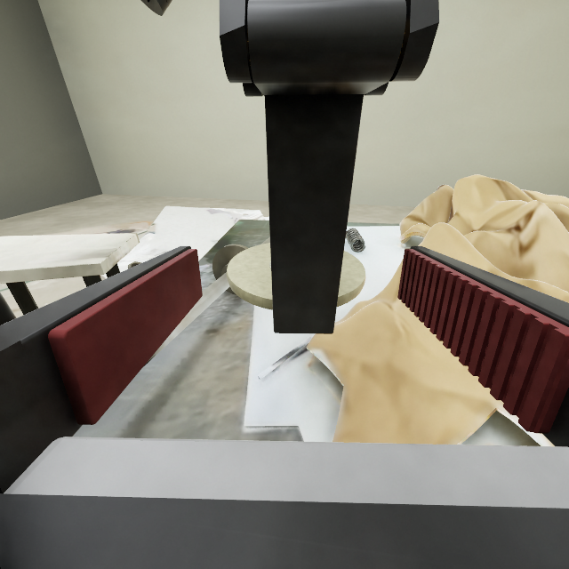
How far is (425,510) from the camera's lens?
2.0 cm

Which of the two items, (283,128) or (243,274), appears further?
(243,274)

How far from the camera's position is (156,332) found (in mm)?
78

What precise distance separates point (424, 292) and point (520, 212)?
328 mm

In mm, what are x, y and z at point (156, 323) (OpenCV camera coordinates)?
(-37, 11, 78)

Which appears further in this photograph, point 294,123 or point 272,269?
point 272,269

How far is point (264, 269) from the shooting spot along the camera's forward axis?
0.421 feet

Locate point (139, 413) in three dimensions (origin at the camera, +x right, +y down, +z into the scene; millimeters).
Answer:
(-108, 96, 200)

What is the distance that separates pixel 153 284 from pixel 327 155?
0.06 m

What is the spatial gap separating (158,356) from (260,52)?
258 mm

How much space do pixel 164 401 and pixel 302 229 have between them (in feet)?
0.64

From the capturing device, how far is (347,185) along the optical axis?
73 millimetres

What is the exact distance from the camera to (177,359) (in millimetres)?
247

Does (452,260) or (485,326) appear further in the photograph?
(452,260)

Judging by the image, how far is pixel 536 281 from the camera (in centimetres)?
23.6

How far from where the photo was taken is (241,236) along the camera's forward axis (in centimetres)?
53.4

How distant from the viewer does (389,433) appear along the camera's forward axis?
6.68 inches
